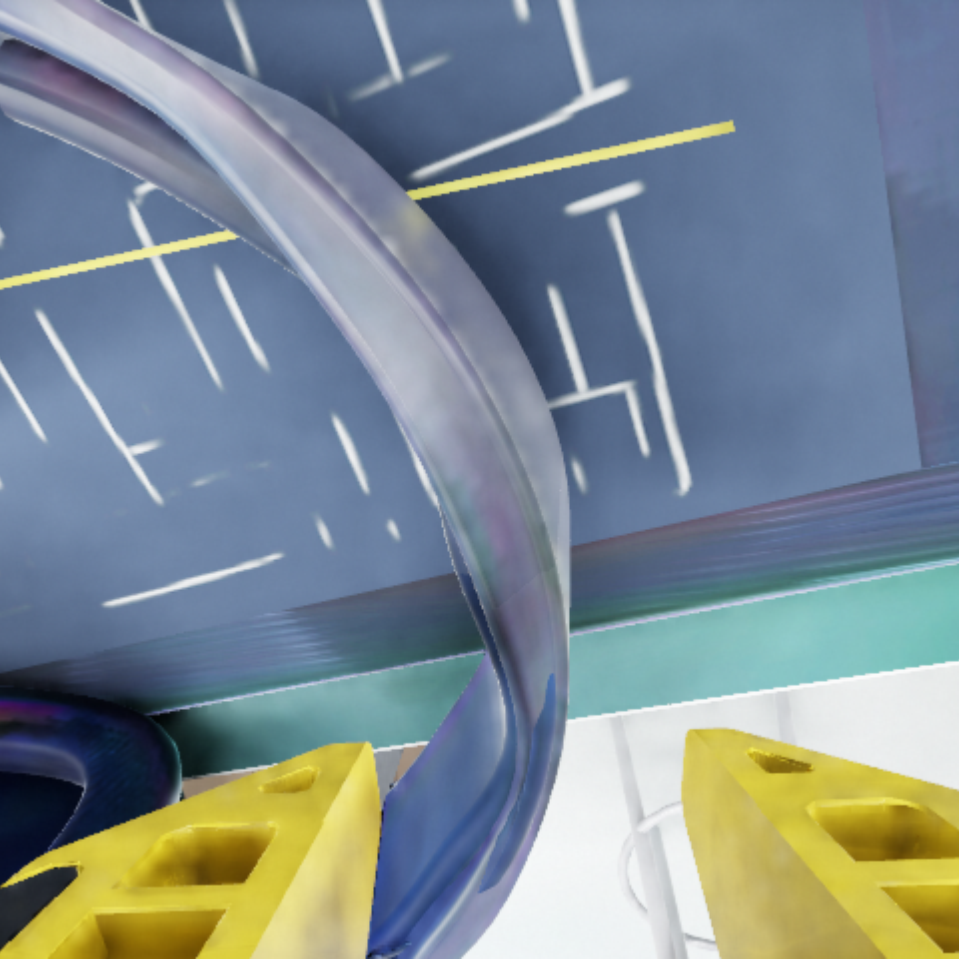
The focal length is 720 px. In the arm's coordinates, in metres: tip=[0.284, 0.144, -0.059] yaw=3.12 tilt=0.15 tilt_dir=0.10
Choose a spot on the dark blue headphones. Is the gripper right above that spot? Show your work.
Dark blue headphones: at (402, 262)
Where the gripper would land: (533, 734)
Gap right in the image ≈ -0.013 m
Gap up in the image ≈ 0.062 m
Image right, in the arm's axes = (cos(yaw), sin(yaw)) = (cos(3.12), sin(3.12)) = (-1.000, 0.022)
Image up, in the arm's axes = (-sin(yaw), cos(yaw)) = (-0.022, -1.000)
Move = gap right × image right + gap up × image up = -0.013 × (-1.000, 0.022) + 0.062 × (-0.022, -1.000) = (0.012, -0.062) m
Target = tip + move = (0.284, 0.144) + (0.012, -0.062) = (0.296, 0.082) m
Length of the move = √(0.012² + (-0.062)²) = 0.063 m
Lined up (within 0.02 m)? 0.063 ≥ 0.02, so no
